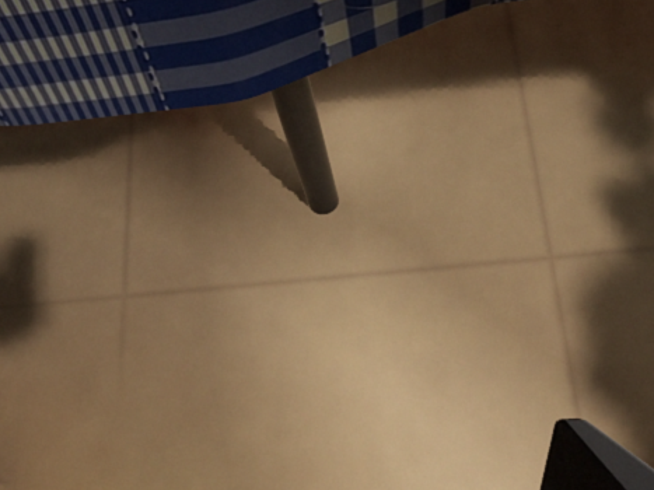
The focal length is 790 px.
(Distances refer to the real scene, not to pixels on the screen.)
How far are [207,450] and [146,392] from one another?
0.328 ft

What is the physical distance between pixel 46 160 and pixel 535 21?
25.88 inches

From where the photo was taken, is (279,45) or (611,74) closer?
(279,45)

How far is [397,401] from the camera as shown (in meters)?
0.860

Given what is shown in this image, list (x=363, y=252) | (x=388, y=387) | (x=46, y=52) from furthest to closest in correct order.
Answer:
(x=363, y=252)
(x=388, y=387)
(x=46, y=52)

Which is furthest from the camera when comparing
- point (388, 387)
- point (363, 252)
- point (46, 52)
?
point (363, 252)

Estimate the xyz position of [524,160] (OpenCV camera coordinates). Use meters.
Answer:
(0.234, -0.100, 0.947)

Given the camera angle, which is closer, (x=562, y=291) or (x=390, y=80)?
(x=562, y=291)

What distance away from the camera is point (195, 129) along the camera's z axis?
3.340ft

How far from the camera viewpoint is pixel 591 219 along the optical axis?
910mm

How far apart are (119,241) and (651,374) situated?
2.056 ft

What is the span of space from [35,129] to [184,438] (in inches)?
18.61

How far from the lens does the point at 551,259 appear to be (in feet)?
2.946

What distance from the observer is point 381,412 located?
2.812 feet

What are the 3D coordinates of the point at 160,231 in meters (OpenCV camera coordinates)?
(-0.206, -0.016, 0.970)

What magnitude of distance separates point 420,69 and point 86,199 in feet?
1.503

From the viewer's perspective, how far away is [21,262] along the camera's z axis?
3.205ft

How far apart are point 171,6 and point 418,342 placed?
663 millimetres

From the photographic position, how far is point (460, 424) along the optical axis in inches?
33.18

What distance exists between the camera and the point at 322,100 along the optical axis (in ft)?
3.317

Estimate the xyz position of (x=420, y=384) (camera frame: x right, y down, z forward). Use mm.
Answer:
(102, 152, 863)

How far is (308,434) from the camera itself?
85.7cm
